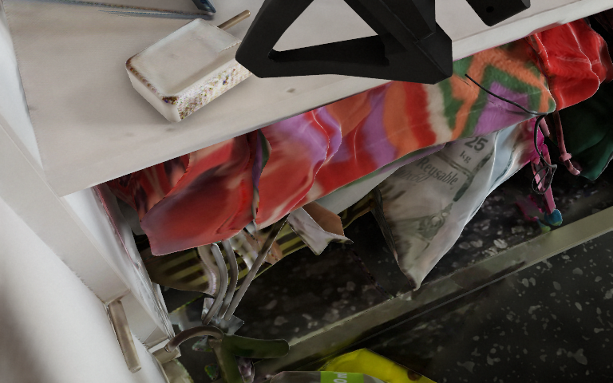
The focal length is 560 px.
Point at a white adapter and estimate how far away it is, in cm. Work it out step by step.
Location: (183, 56)
Edge pixels: (143, 96), (238, 38)
Span in pixels = √((238 - 143)² + (96 - 38)²) = 111 px
Physical span ≈ 6.2 cm
Depth = focal length × physical span / span in pixels = 560 × 6.2 / 111 = 31.3 cm
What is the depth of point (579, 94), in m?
0.580
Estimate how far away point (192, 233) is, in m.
0.474
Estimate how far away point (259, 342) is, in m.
0.589
